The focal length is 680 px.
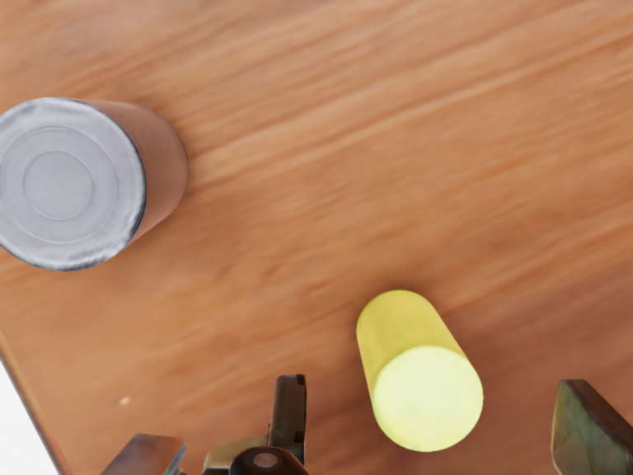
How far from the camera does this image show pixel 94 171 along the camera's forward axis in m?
0.166

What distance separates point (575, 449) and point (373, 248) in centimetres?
10.1

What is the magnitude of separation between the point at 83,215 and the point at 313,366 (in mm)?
106

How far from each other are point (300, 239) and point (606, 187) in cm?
10.6

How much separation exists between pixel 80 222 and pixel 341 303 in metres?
0.100

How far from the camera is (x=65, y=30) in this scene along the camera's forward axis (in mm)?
219

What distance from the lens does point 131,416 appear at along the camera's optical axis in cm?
24.3

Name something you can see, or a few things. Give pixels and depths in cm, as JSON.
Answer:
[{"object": "grey cylinder", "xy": [49, 181], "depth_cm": 16.6}, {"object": "yellow cylinder", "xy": [420, 406], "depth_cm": 17.9}]

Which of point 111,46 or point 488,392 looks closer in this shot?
point 111,46

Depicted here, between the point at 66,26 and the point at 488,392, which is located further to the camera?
the point at 488,392

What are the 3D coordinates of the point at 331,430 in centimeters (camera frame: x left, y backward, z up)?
(-0.6, -24.5, -7.0)

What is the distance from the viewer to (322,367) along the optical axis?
0.241 metres

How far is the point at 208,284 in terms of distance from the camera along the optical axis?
0.769 ft

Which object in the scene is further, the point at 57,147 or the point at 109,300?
the point at 109,300

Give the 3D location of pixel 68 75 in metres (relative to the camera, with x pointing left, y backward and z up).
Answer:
(0.081, -0.221, 0.053)

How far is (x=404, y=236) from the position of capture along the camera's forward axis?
0.763 ft

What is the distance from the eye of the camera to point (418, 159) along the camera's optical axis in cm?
22.8

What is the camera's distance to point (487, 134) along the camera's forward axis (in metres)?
0.227
